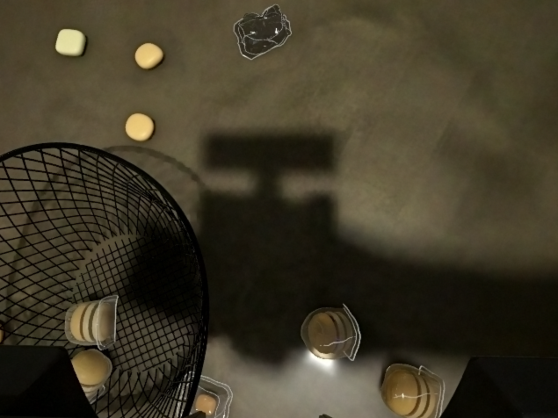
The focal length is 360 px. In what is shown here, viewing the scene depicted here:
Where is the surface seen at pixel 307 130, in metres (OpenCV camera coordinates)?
(0.023, -0.065, 0.301)

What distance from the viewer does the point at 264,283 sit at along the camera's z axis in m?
0.283

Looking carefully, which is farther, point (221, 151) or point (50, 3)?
point (50, 3)

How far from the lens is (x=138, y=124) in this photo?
297 millimetres

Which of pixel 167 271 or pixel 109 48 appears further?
pixel 109 48

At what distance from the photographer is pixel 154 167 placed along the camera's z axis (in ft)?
0.994

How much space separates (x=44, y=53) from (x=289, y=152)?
250 mm

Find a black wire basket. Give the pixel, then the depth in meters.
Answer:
(203, 281), 0.178 meters

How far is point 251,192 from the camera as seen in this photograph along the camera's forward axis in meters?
0.295

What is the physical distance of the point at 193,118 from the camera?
1.010 feet

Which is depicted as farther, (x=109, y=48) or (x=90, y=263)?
(x=109, y=48)

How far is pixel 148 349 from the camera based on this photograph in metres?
0.280

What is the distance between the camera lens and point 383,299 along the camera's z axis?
0.277 metres

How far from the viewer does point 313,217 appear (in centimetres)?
28.9

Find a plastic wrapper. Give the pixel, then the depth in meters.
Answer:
[249, 29], 0.297 meters

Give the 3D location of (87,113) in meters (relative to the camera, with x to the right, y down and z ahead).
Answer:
(-0.172, -0.085, 0.314)

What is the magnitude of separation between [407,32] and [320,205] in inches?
6.42

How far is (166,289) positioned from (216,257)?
4.8cm

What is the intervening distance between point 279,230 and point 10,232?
234 millimetres

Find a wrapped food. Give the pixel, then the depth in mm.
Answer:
[99, 317], 258 mm
